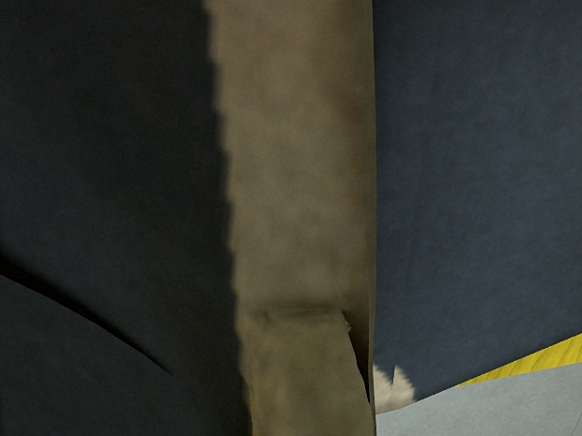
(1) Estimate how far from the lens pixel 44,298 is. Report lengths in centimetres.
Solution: 10.7 cm
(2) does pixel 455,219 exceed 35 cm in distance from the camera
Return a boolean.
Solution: false
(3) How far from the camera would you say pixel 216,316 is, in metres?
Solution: 0.085 m
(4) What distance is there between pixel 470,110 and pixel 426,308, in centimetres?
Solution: 4.8 cm
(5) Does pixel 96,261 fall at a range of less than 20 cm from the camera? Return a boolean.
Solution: true
